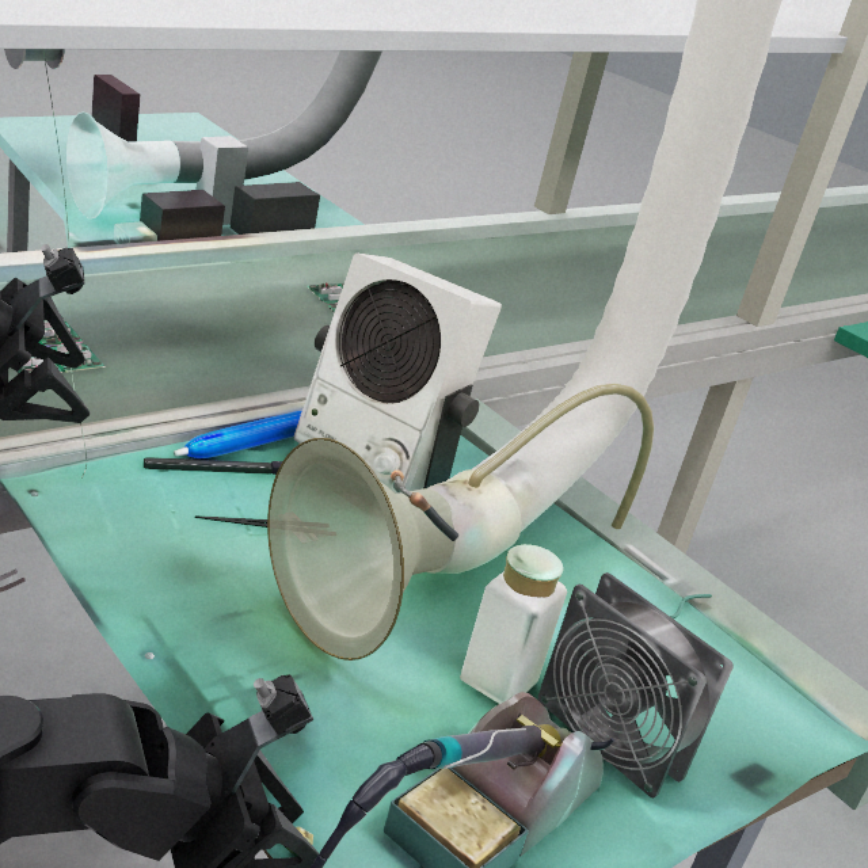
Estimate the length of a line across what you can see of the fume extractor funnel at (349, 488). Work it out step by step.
True size ≈ 13.9 cm
Edge pixels: (311, 439), (414, 573)
Apparent size = √((414 − 311)² + (573 − 439)²) = 169 px
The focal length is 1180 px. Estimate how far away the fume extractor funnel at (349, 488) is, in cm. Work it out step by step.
Distance from the camera = focal length × true size / apparent size = 1180 × 13.9 / 169 = 97.1 cm
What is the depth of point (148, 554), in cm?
109.4
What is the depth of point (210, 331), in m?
1.528
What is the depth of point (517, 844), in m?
0.822
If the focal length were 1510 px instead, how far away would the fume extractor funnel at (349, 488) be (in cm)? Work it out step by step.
Distance from the camera = focal length × true size / apparent size = 1510 × 13.9 / 169 = 124.2 cm
